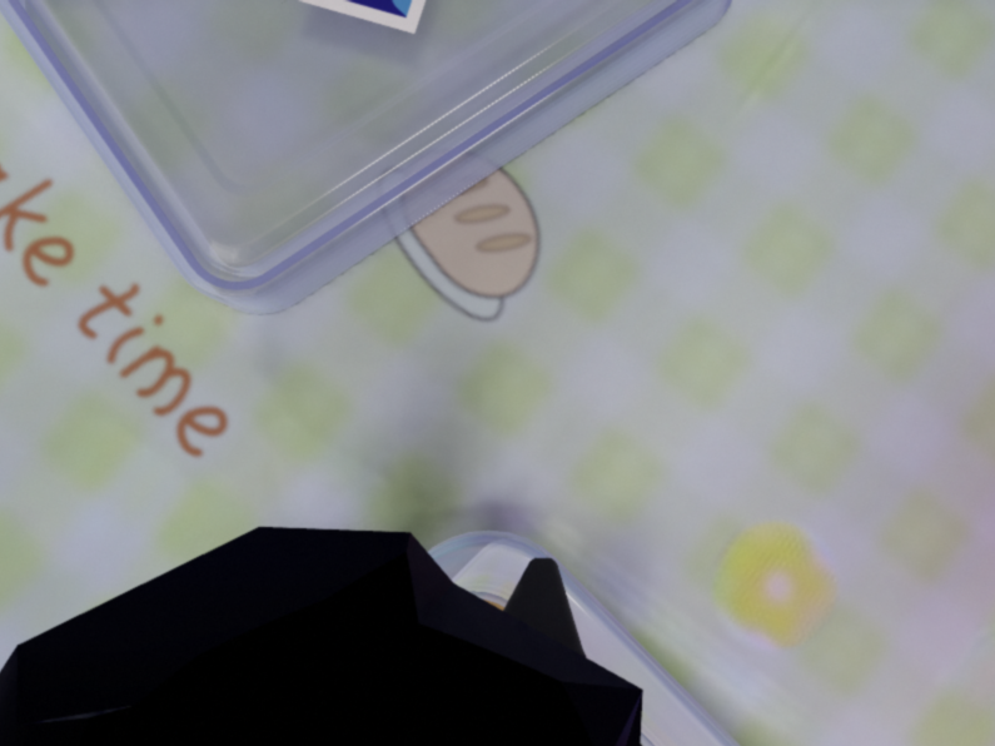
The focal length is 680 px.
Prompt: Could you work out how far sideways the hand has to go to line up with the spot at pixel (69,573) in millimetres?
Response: left: 154 mm

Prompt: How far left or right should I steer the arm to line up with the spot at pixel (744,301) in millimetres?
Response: right: 62 mm

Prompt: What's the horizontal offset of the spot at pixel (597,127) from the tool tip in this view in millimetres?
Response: right: 13 mm

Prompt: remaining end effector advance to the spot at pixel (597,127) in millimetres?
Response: 146 mm

